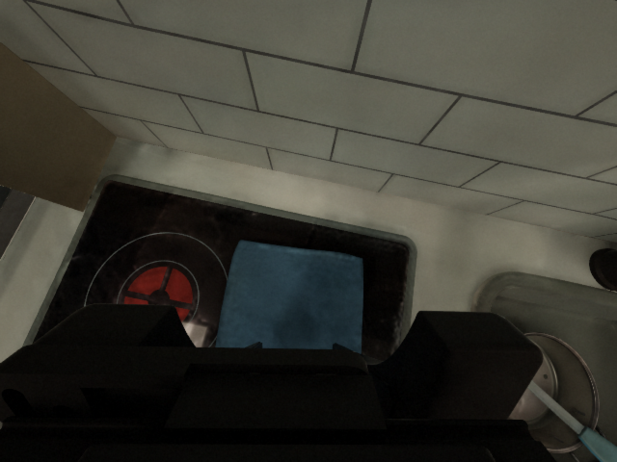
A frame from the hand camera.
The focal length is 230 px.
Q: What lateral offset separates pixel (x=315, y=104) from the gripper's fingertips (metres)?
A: 0.012 m to the right
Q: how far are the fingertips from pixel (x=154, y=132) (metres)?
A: 0.201 m
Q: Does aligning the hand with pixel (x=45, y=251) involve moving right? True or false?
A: false
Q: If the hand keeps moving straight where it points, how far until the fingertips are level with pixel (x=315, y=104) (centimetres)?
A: 3.1 cm
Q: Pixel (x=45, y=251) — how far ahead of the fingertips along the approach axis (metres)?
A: 0.057 m
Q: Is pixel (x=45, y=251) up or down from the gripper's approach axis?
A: up
